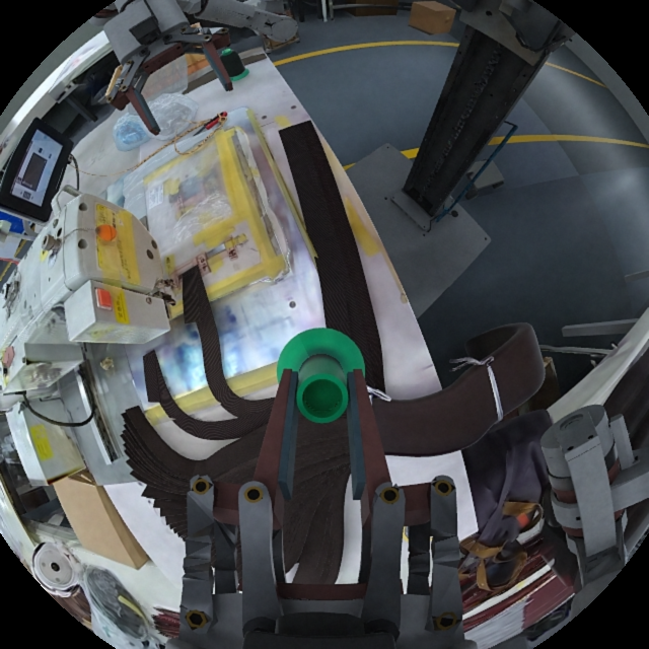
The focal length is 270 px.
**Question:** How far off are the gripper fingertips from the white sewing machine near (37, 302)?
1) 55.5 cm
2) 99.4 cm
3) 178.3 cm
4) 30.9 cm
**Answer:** 4

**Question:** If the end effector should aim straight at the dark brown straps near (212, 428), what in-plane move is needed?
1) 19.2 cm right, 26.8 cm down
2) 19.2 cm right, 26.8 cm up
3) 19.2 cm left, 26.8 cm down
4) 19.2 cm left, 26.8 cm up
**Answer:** 3

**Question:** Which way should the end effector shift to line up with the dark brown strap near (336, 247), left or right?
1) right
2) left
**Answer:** 1

